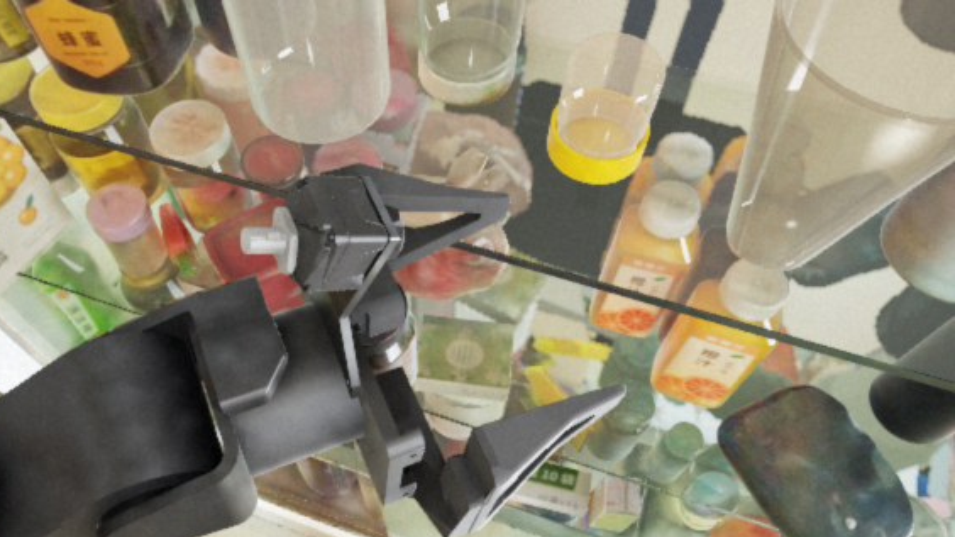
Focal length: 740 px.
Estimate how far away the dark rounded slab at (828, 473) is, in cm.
56.9
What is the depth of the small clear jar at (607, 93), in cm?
36.4
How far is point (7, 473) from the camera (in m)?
0.26
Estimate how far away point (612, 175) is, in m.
0.41
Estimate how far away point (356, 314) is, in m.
0.27
